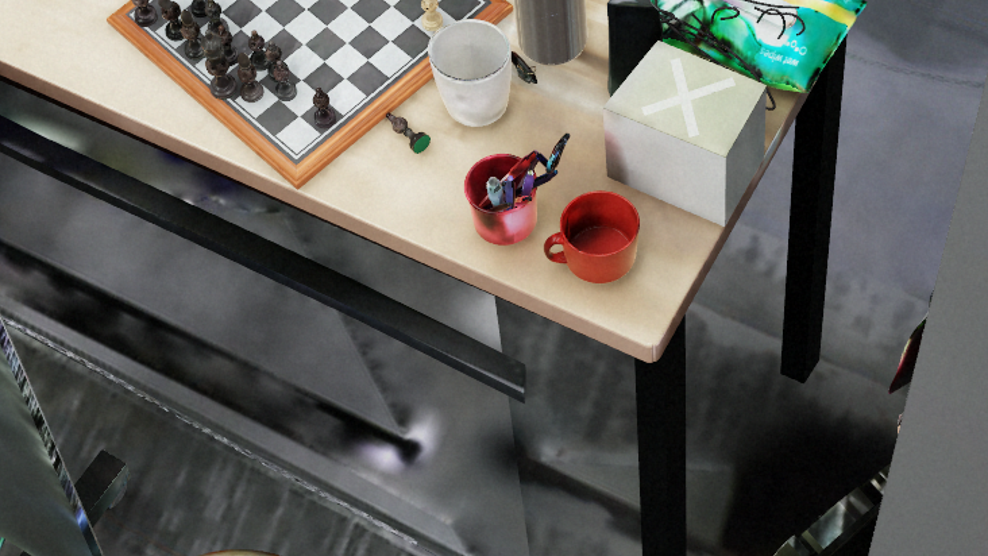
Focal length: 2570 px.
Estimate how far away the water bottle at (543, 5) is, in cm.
322.2
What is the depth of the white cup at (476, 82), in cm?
329.1
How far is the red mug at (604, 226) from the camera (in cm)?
307.8
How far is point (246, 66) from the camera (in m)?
3.22
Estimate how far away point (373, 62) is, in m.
3.29
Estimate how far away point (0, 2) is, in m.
3.43
